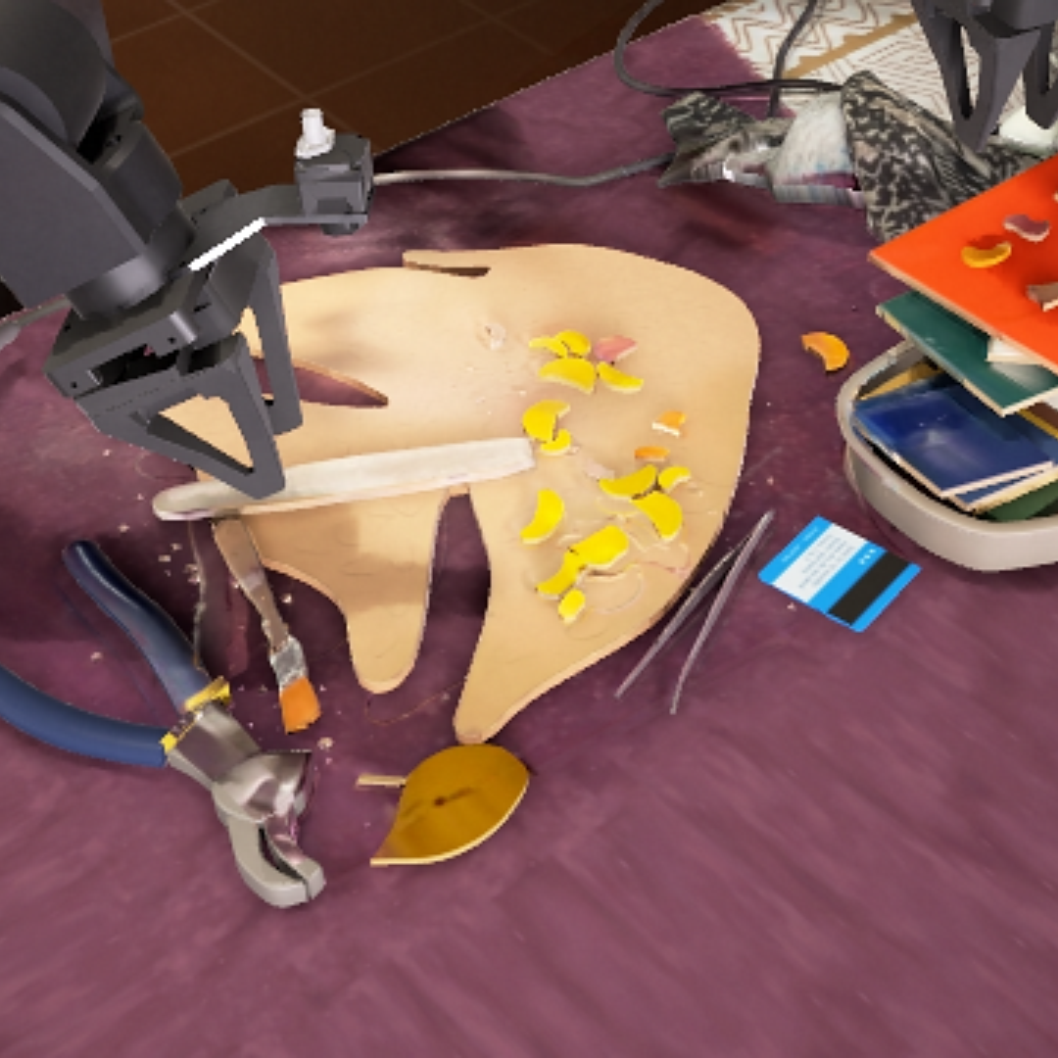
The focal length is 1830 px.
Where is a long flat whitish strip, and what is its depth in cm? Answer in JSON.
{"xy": [330, 486], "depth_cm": 85.3}
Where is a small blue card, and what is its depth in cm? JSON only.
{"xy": [827, 565], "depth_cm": 81.2}
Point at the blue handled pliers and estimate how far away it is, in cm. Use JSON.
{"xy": [251, 803], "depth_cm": 71.9}
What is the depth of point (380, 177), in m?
1.046
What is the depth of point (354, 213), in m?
0.673
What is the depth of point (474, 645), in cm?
79.3
